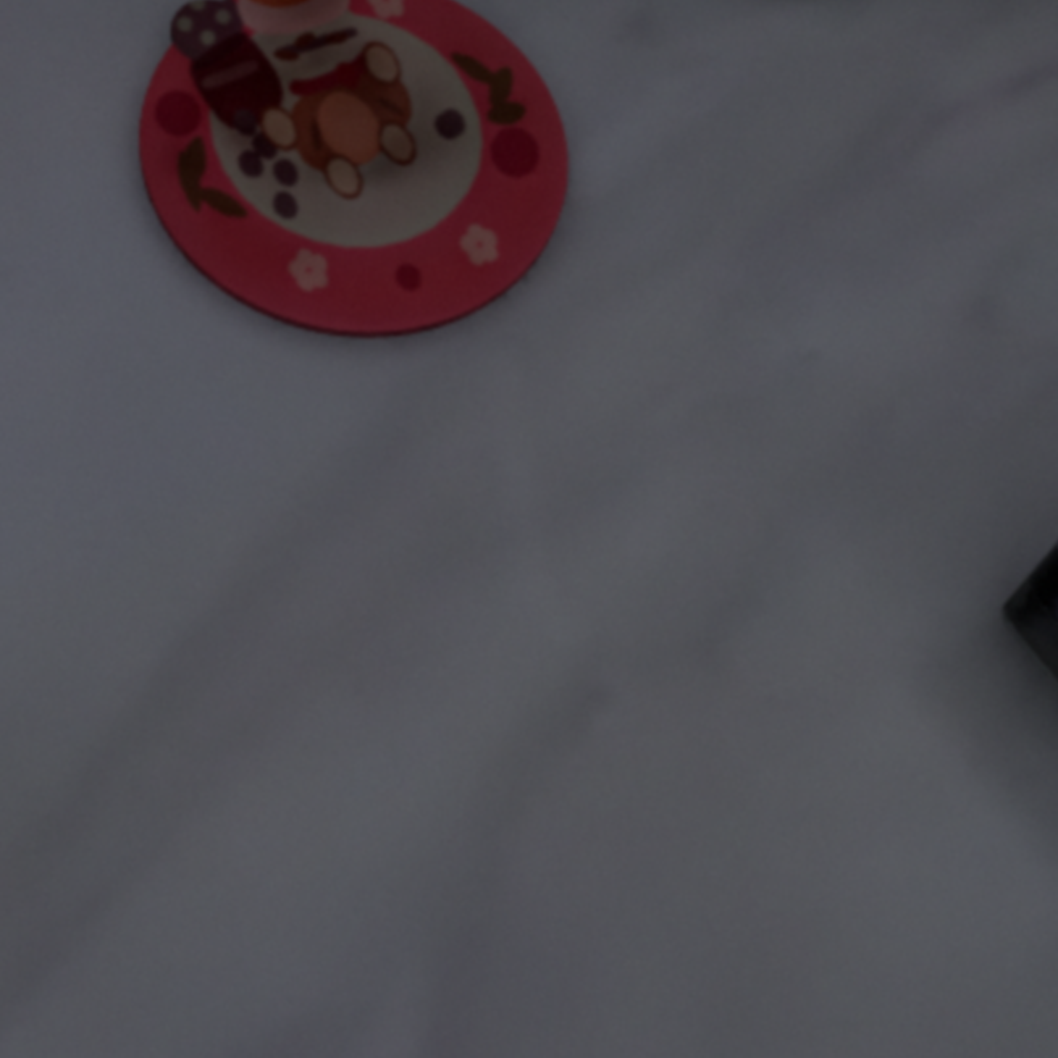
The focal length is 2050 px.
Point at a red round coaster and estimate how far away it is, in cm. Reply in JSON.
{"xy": [410, 114], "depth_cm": 53.4}
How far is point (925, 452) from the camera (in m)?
0.513
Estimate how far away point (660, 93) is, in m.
0.549
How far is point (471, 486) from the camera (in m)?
0.496
